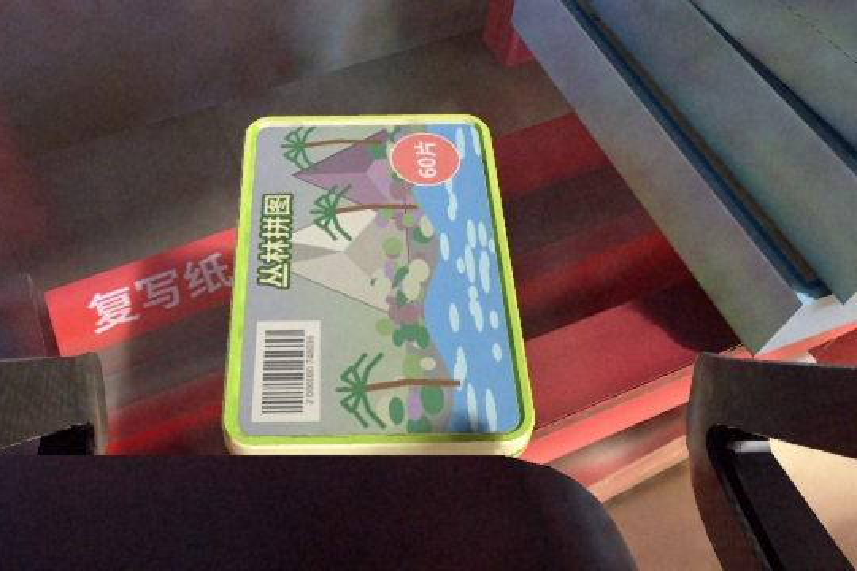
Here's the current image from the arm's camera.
Reaching the blue box @ 626,151 means the fingers travel 7.1 centimetres right, 1.9 centimetres up and 11.5 centimetres forward.
In the tool frame, the point at 708,148 is offset from the fingertips by 8.4 centimetres right, 2.3 centimetres up and 9.3 centimetres forward.
The straight-line distance between the gripper tips and the green puzzle box @ 378,264 is 7.4 centimetres.
Compared with the jaws, the point at 810,0 is off to the right.
The side of the gripper that the point at 673,68 is on is the right.
The camera depth at the point at 673,68 is 19.5 centimetres.
